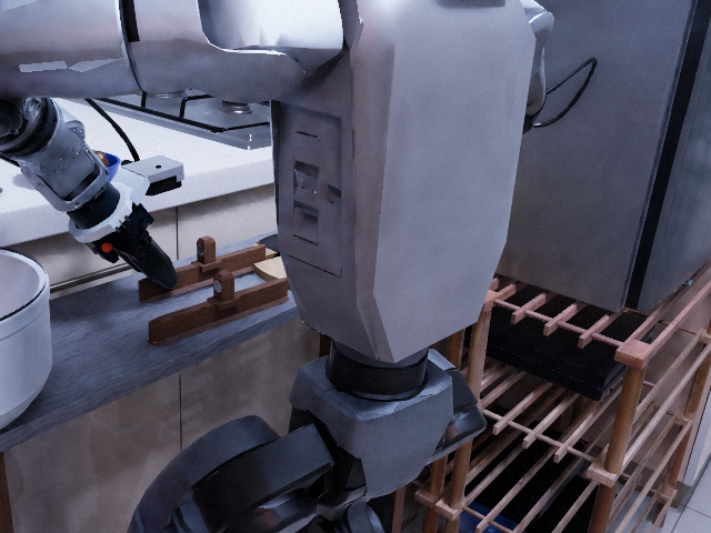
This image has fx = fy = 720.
Prompt: Quick one: the surface at (x=399, y=158) or the wooden rack at (x=444, y=494), which is farther out from the camera?
Response: I think the wooden rack at (x=444, y=494).

Prompt: Give the depth of the batten at (x=239, y=258) relative to the camera. In cm, please. A rough figure will do.
Response: I'd say 85 cm.

Prompt: Looking at this photo, what's the depth of the surface at (x=607, y=197)? In cm, please. A rough figure will do.
Response: That's 96 cm.

Prompt: what is distance of the surface at (x=253, y=522) to the camera
In cm, please. A rough figure will do.
Response: That's 59 cm.

Prompt: For this image, determine the depth of the surface at (x=74, y=101). In cm, please. A rough figure will do.
Response: That's 125 cm.

Prompt: Assess if the surface at (x=648, y=20) is at a larger distance from the camera than the surface at (x=92, y=29). Yes or no?
Response: Yes.

Prompt: So how far away from us is the surface at (x=613, y=41) in this picture? In cm, please. A rough figure will do.
Response: About 91 cm from the camera.

Prompt: Straight-line distance, the surface at (x=399, y=158) to the batten at (x=239, y=258)? In cm, please. A rough figure will do.
Response: 40 cm or so.

